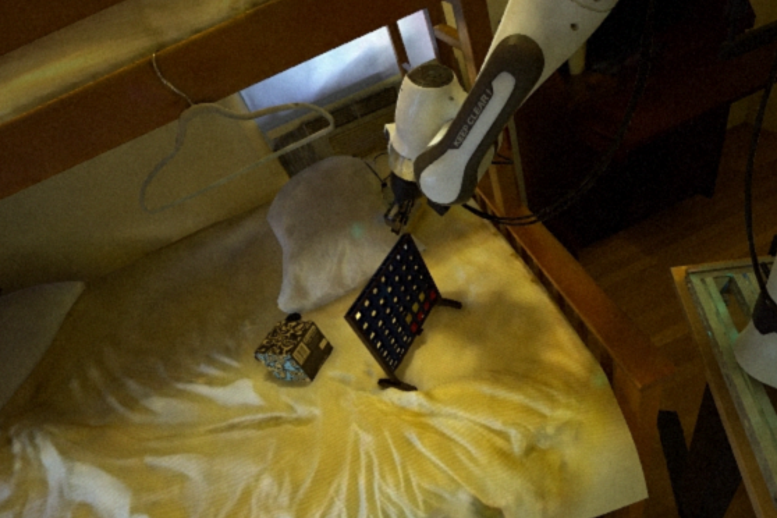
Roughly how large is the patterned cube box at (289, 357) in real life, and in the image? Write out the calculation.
Actual span ≈ 17.9 cm
Edges: (275, 376), (315, 324)
Apparent span = √((315 - 275)² + (376 - 324)²) = 66 px
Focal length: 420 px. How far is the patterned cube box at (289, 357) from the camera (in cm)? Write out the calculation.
Distance = focal length × actual span / apparent span = 420 × 17.9 / 66 = 113.9 cm
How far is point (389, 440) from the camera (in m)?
0.849
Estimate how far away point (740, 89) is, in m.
1.379
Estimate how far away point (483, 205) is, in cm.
138.6
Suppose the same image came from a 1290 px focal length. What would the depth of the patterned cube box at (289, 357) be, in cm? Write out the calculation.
Distance = focal length × actual span / apparent span = 1290 × 17.9 / 66 = 349.9 cm
